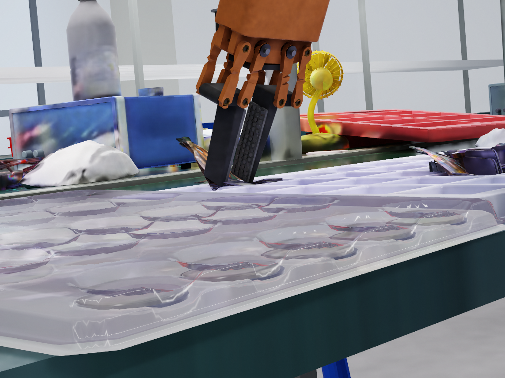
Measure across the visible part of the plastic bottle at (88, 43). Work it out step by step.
Physical span: about 7.5 cm
Opposite edges: (67, 46), (116, 41)
Span in the image = sqrt((116 - 67)^2 + (46 - 41)^2) = 49 px
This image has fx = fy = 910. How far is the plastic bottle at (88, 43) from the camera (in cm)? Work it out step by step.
Depth = focal length * physical span / span in the image = 910 * 7.5 / 49 = 139.3 cm
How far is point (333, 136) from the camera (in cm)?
160.7
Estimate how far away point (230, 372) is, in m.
0.31
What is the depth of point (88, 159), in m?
1.21
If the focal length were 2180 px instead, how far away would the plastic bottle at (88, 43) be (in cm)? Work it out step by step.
Depth = focal length * physical span / span in the image = 2180 * 7.5 / 49 = 333.7 cm
